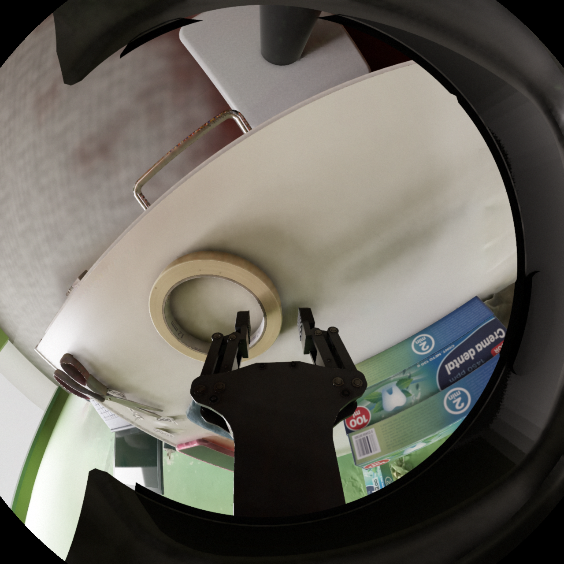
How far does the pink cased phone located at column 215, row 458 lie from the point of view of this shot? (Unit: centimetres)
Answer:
35.3 centimetres
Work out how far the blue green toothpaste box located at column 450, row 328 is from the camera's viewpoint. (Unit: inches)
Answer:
7.9 inches
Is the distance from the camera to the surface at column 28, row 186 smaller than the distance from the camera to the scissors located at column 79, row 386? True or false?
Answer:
False
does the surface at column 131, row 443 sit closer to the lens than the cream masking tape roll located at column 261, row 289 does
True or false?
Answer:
False
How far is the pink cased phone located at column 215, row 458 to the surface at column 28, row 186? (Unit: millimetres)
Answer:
1698 millimetres
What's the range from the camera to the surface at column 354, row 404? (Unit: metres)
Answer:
0.124 metres
